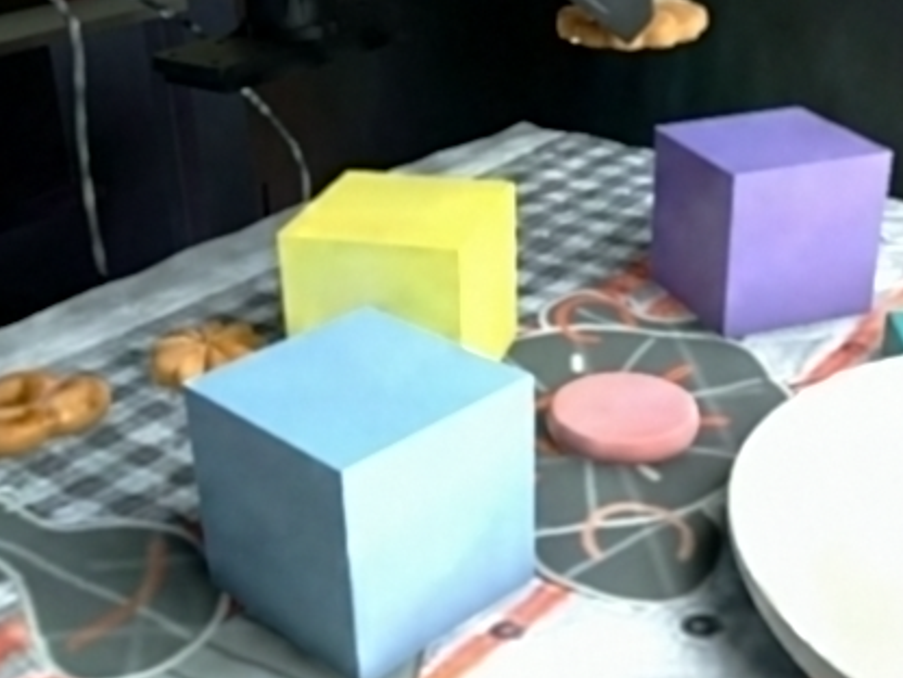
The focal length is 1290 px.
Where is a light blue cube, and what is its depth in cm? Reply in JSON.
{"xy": [383, 518], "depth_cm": 28.4}
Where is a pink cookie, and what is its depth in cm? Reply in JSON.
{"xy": [593, 422], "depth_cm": 38.6}
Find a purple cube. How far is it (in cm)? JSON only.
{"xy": [734, 192], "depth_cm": 42.6}
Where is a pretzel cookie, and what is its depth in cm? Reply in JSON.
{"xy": [31, 394], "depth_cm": 42.0}
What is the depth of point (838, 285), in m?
0.455
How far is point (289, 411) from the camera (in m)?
0.295
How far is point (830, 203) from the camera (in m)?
0.439
